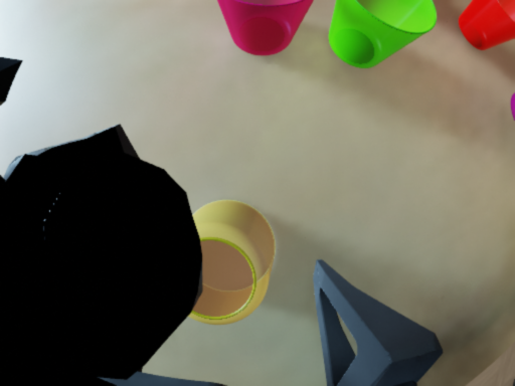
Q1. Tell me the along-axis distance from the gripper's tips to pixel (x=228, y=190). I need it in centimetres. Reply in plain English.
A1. Estimated 8.8 cm.

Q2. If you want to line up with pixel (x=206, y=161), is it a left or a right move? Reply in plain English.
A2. My answer: left.

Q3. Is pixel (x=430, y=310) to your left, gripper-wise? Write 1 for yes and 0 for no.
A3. 0

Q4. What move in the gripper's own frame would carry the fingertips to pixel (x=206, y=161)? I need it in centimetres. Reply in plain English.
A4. You'd move 2.9 cm to the left, 2.2 cm up and 9.9 cm forward.

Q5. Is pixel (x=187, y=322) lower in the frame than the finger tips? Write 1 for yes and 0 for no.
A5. 1.

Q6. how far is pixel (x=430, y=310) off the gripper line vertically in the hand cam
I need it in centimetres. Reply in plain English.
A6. Around 11.1 cm down, I think.

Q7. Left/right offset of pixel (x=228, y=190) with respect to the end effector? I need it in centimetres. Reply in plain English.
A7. I'd say 1.1 cm to the left.

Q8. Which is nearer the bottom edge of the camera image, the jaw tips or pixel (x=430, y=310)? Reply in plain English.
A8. Pixel (x=430, y=310) is nearer the bottom of the camera image than the jaw tips.

